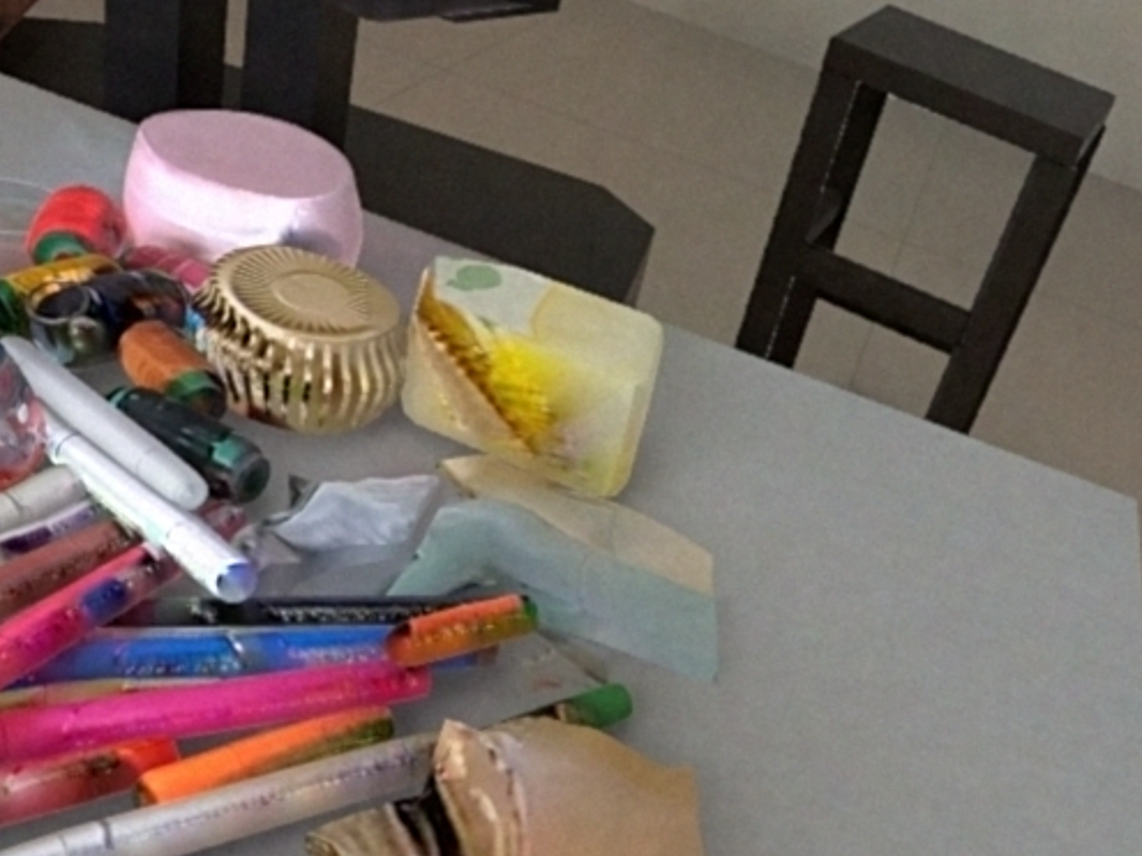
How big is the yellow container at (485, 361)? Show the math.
True size ≈ 9.9 cm
Opposite edges: (408, 329), (645, 414)
Size in the image = √((645 - 408)² + (414 - 329)²) = 252 px
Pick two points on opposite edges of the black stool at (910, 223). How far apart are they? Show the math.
True size ≈ 28.9 cm
Opposite edges: (871, 322), (984, 41)
Size in the image = √((984 - 871)² + (322 - 41)²) = 303 px
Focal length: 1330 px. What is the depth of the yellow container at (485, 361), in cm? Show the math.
Distance = focal length · true size / size in the image = 1330 · 9.9 / 252 = 52.2 cm
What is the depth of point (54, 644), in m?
0.361
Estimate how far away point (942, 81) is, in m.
1.054
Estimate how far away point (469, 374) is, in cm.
51.7
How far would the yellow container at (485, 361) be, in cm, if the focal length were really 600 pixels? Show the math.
Distance = focal length · true size / size in the image = 600 · 9.9 / 252 = 23.6 cm
